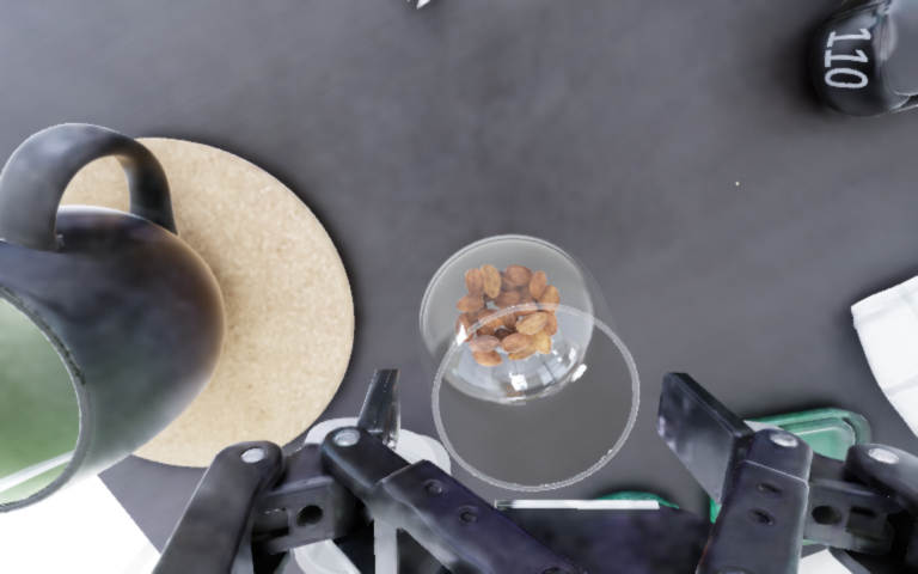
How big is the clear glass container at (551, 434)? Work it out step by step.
Physical span ≈ 10.4 cm
Edges: (465, 245), (575, 481)
Apparent span = sqrt((575 - 465)^2 + (481 - 245)^2) = 260 px
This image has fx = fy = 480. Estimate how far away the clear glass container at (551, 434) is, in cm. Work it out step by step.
Distance = focal length * physical span / apparent span = 480 * 10.4 / 260 = 19.2 cm
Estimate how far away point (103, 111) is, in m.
0.237
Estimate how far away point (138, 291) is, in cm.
17.2
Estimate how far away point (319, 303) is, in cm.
25.3
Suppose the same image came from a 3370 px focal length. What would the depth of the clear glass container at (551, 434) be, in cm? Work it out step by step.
Distance = focal length * physical span / apparent span = 3370 * 10.4 / 260 = 134.8 cm
